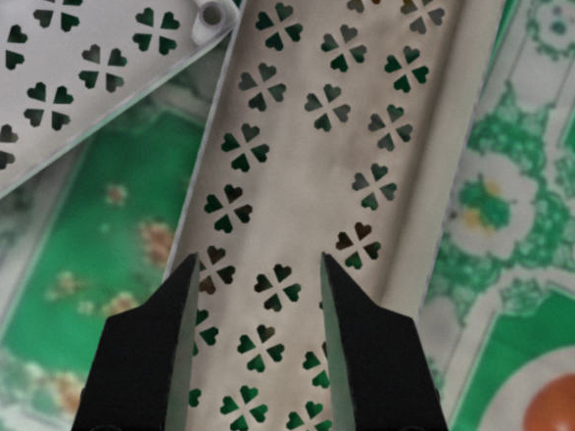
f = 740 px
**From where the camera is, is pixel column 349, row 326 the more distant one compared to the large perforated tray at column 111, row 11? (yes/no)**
no

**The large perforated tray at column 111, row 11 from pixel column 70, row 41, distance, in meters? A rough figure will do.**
roughly 0.02m

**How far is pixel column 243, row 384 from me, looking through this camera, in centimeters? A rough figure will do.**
roughly 31cm

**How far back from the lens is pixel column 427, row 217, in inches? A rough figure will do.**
roughly 12in

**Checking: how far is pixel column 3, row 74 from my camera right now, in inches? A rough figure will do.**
roughly 11in

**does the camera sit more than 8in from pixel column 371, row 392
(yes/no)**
no

